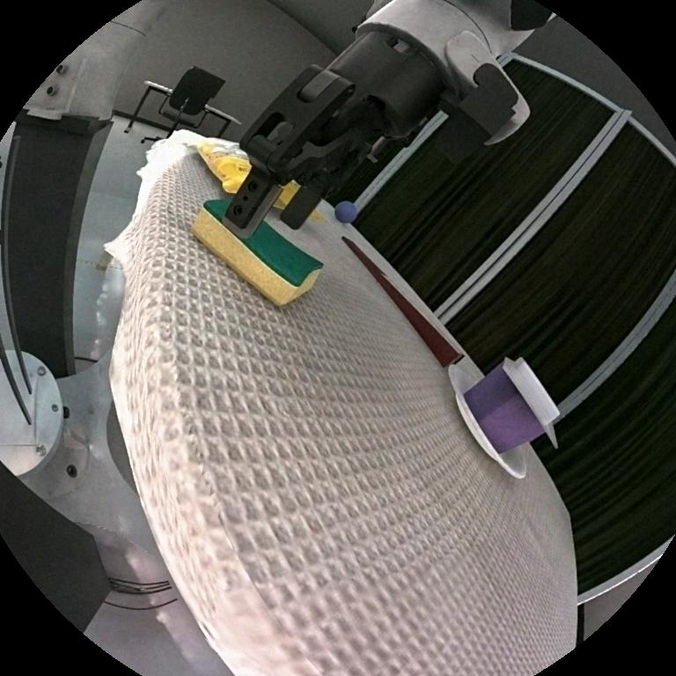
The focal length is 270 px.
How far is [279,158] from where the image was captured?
10.0 cm

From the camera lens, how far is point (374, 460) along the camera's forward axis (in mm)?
139

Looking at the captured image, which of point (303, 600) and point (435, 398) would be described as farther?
point (435, 398)

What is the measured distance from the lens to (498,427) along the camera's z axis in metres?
0.25

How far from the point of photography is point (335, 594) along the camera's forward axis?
0.07 m

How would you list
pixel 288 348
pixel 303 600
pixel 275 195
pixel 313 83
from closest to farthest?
pixel 303 600 → pixel 313 83 → pixel 275 195 → pixel 288 348

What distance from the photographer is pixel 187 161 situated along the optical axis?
11.42 inches

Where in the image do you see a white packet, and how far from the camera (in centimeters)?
[521, 369], 22.2 centimeters

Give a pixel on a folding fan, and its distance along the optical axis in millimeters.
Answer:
[429, 334], 366 millimeters

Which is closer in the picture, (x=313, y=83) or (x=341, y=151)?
(x=313, y=83)

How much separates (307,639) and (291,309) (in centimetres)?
19.3

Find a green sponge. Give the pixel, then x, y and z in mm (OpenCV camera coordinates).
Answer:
[263, 270], at (-49, -45, 171)

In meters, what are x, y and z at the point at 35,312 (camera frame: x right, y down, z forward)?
(-0.569, -0.049, 0.271)

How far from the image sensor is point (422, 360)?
31.0cm

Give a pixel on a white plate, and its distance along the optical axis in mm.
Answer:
[515,461], 257 mm

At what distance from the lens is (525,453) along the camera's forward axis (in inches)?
14.37

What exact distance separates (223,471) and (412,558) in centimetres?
10.3

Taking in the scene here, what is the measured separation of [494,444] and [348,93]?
340 mm

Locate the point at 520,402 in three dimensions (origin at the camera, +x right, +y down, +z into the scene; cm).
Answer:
(19.3, 6.8, 23.3)

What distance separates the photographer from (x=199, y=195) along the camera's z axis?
0.759 ft

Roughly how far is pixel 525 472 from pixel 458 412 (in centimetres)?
11.8
